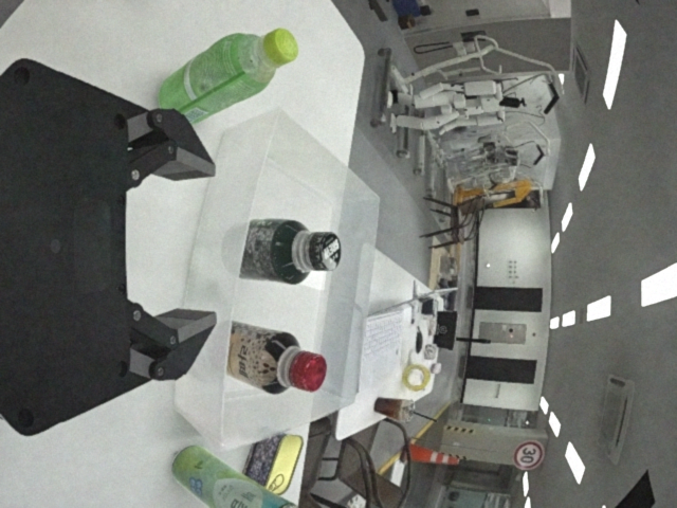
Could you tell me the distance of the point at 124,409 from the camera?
221 mm

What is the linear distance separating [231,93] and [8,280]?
0.760 feet

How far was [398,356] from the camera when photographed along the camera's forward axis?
1131mm

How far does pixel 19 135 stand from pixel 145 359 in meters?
0.091

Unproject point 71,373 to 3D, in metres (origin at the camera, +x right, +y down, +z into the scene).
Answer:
(-0.062, 0.027, 0.048)

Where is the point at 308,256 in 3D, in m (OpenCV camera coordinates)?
(-0.027, 0.002, 0.277)

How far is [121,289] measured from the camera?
0.070 m

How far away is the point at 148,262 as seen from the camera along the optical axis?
258mm

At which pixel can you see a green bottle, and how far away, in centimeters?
[244, 64], 19.9 centimeters

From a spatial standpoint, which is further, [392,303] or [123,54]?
[392,303]

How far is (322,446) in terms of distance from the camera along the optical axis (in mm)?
1193

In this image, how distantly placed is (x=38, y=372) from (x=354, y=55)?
2.504 ft

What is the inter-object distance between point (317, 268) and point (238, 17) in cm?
36.4

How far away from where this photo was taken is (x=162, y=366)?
0.102 m

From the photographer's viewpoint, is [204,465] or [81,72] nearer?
[81,72]

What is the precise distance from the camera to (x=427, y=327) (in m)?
1.557

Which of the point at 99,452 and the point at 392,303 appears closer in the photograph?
the point at 99,452

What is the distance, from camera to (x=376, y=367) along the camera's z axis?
0.951 m
